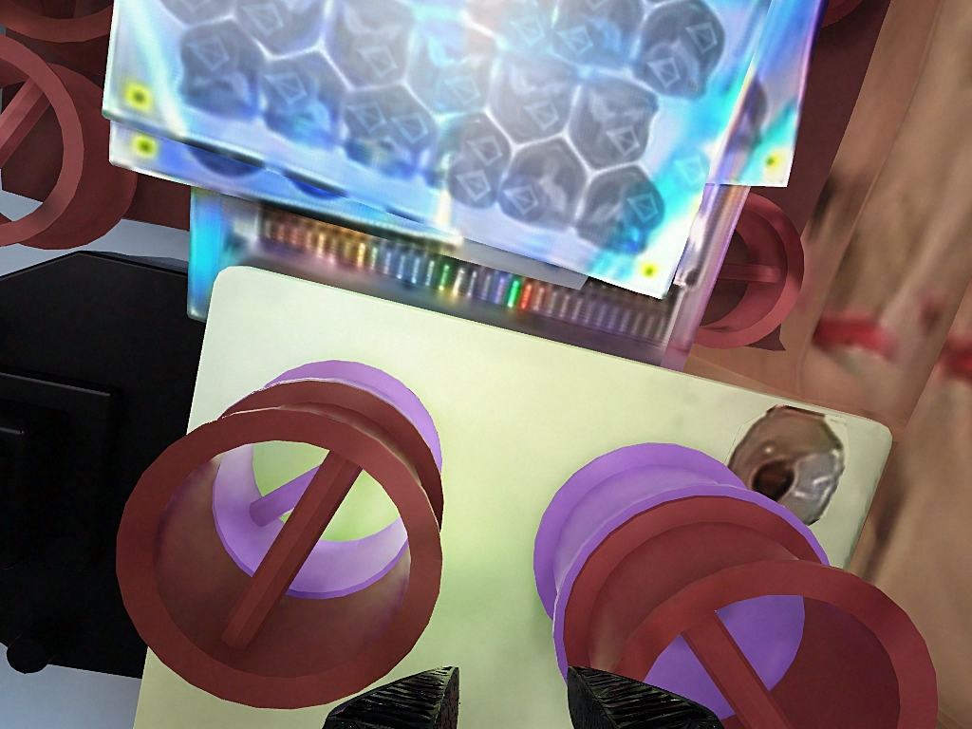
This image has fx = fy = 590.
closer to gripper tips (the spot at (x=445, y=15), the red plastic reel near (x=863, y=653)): the red plastic reel near (x=863, y=653)
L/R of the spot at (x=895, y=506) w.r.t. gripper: right
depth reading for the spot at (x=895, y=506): 0.330 m
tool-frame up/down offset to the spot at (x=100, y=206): up 0.222 m
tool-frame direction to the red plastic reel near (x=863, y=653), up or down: down
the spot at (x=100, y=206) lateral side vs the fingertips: left
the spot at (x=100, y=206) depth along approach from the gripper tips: 0.211 m
